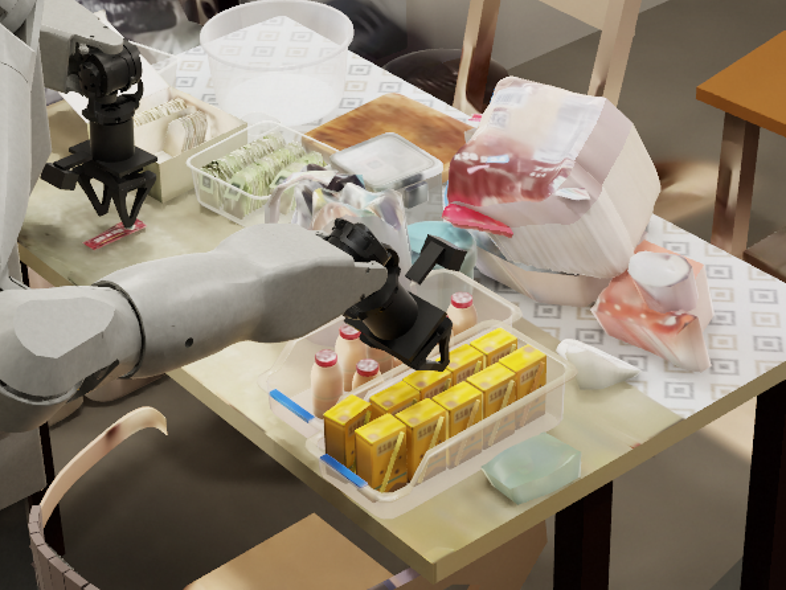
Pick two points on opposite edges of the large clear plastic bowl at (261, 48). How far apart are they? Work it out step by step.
Actual size ≈ 20.9 cm
Edge pixels: (202, 48), (346, 71)
Apparent size = sqrt((346 - 202)^2 + (71 - 48)^2) = 146 px
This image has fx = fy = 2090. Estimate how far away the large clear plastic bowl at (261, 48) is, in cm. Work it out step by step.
Depth = focal length * actual size / apparent size = 2090 * 20.9 / 146 = 299.2 cm
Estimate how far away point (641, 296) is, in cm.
247.7
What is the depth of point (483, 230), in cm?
253.0
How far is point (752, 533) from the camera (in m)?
2.661
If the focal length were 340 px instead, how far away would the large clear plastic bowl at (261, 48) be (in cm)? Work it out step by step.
Depth = focal length * actual size / apparent size = 340 * 20.9 / 146 = 48.7 cm
